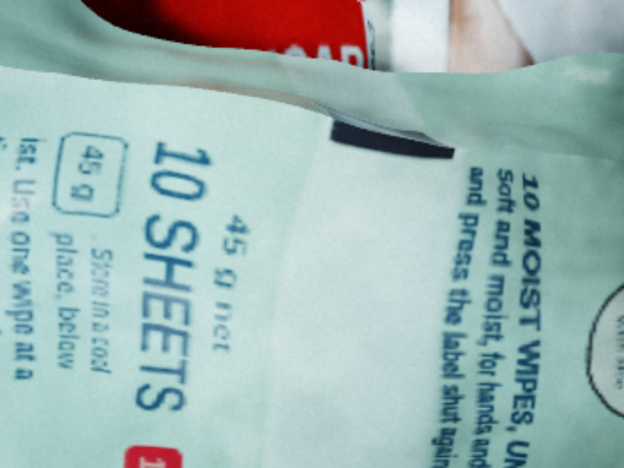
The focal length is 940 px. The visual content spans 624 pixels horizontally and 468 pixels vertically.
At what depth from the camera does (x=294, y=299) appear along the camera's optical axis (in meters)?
0.074

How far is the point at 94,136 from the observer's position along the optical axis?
0.234ft

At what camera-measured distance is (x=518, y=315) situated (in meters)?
0.076

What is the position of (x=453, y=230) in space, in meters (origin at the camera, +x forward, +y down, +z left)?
(0.075, 0.000, -0.011)

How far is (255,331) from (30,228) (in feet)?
0.062

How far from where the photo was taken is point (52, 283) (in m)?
0.072

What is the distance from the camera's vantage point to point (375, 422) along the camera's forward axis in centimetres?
7.7

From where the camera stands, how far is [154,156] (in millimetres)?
72

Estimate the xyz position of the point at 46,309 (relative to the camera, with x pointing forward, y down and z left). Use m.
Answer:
(0.073, 0.006, 0.020)

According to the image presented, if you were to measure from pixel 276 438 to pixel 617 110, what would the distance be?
0.146ft

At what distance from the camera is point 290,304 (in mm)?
74

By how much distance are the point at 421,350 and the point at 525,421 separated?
13mm

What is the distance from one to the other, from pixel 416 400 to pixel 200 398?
0.70 inches

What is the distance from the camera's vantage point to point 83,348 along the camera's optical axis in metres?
0.075

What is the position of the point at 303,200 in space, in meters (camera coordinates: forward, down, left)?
(0.073, -0.003, 0.001)

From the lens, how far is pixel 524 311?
76mm

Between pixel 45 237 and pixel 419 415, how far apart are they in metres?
0.033
